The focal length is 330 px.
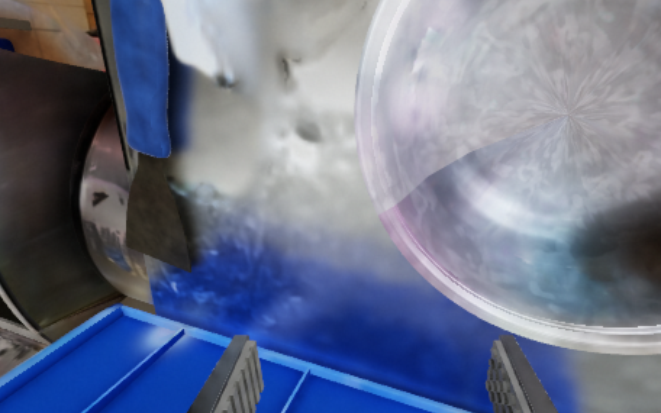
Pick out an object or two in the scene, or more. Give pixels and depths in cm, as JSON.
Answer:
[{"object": "blue handled scraper", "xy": [138, 51], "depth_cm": 20.8}]

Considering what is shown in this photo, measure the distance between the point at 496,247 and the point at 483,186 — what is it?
32 millimetres

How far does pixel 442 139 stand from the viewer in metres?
0.16

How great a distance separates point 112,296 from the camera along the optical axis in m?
0.52

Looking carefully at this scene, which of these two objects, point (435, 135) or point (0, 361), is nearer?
point (435, 135)

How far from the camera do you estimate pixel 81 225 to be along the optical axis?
0.43 meters

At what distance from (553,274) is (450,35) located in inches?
4.80

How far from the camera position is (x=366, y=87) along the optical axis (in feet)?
0.41

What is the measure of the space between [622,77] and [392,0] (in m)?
0.11

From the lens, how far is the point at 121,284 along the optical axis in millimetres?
470

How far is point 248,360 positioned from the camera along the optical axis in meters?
0.12

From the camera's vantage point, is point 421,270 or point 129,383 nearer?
point 421,270

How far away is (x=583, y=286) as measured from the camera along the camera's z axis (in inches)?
5.48

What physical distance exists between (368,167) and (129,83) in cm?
17.1

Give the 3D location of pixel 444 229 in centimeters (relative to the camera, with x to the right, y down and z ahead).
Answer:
(5.8, 1.0, 15.4)

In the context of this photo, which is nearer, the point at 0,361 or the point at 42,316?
the point at 42,316

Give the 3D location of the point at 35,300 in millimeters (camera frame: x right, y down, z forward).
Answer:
(-315, 99, 439)

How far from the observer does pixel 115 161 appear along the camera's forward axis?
0.40 m
